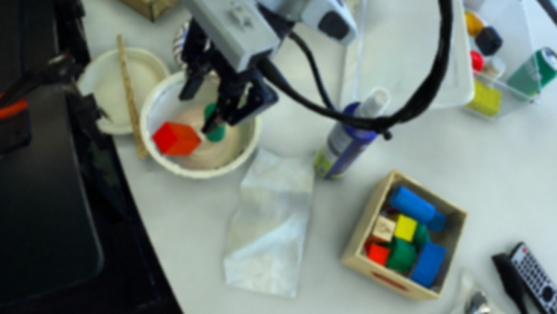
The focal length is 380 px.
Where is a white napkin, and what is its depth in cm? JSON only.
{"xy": [257, 244], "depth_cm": 45.3}
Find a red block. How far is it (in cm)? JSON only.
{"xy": [187, 137], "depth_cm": 46.6}
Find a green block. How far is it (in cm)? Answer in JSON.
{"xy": [402, 256], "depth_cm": 44.3}
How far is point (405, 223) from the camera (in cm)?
46.4
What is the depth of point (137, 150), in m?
0.47
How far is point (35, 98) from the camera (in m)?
0.35
